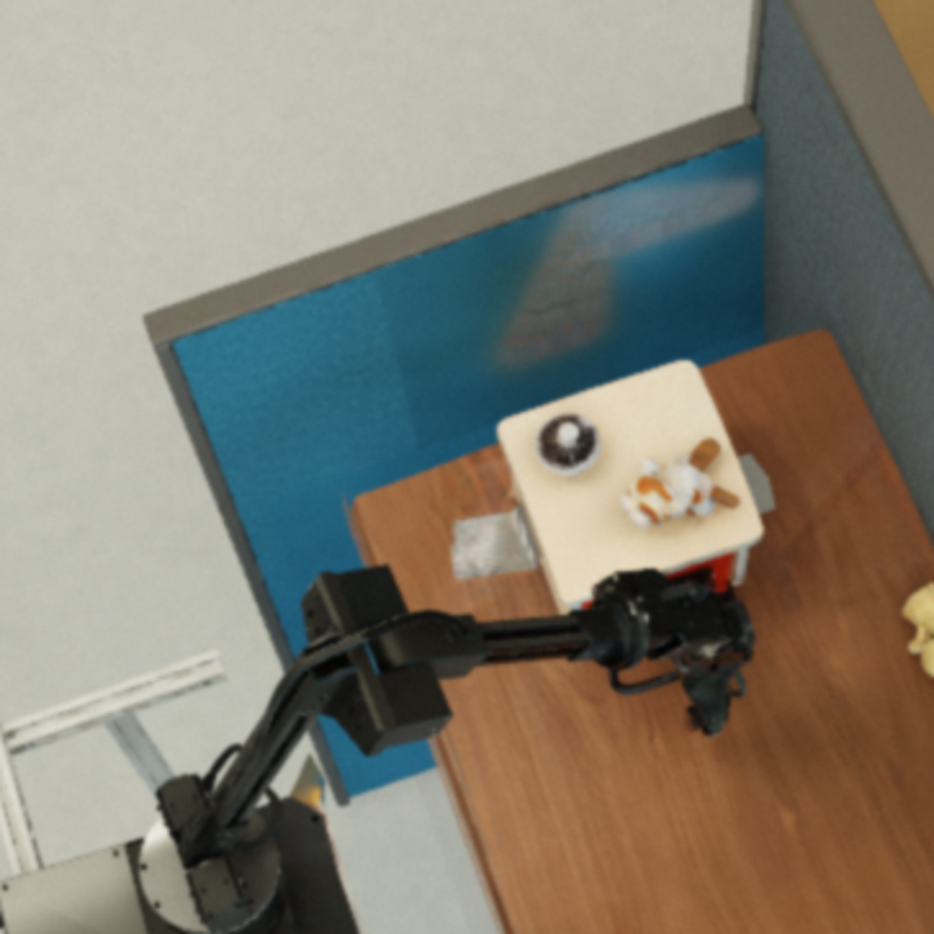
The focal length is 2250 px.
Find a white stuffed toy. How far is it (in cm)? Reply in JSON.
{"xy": [670, 492], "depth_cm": 155.4}
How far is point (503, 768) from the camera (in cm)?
163.9
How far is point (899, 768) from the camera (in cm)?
161.0
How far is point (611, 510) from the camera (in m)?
1.59
